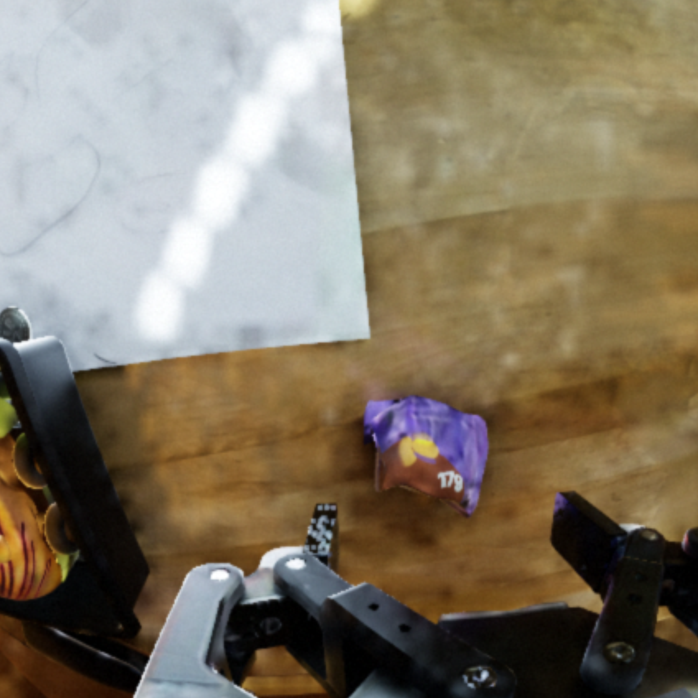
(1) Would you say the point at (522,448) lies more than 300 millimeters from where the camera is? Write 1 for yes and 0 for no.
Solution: 0
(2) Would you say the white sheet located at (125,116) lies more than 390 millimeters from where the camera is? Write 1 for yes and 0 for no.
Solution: 0
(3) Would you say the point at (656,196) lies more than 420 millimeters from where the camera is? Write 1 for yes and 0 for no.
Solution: 0
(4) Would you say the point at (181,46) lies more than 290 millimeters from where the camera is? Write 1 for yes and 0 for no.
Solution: 0
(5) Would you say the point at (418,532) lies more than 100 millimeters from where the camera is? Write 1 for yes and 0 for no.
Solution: 1
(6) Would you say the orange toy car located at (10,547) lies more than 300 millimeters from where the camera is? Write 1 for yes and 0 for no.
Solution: 0
